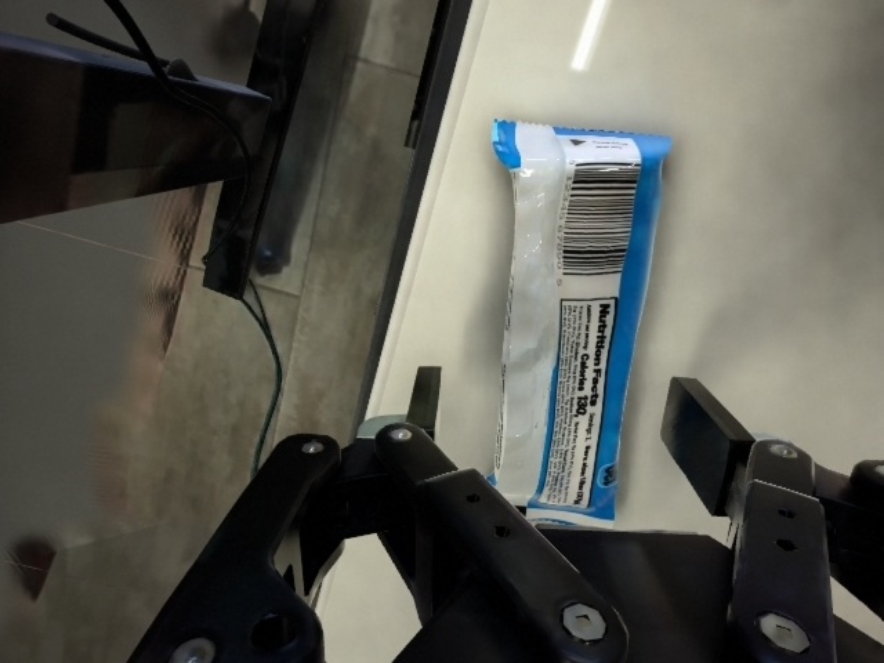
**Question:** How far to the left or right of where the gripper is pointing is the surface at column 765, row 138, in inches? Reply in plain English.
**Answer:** I need to move sideways to line up with the surface at column 765, row 138, and the move is 2 inches right.

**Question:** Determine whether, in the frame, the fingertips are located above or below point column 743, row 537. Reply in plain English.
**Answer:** In the frame, the fingertips are above point column 743, row 537.

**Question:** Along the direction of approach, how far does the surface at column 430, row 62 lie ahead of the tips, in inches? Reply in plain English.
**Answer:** In the pointing direction, the distance still to close between the jaws and the surface at column 430, row 62 is 3 inches.

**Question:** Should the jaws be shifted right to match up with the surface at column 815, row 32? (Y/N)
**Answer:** Y

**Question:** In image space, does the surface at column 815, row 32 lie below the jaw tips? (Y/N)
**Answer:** N.

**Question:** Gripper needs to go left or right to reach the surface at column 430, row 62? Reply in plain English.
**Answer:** The surface at column 430, row 62 is positioned to the gripper's left.

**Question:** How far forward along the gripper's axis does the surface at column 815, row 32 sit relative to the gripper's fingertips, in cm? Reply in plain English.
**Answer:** Counting only the direction the gripper points, the surface at column 815, row 32 is ahead of the jaw tips by 1 centimeter.

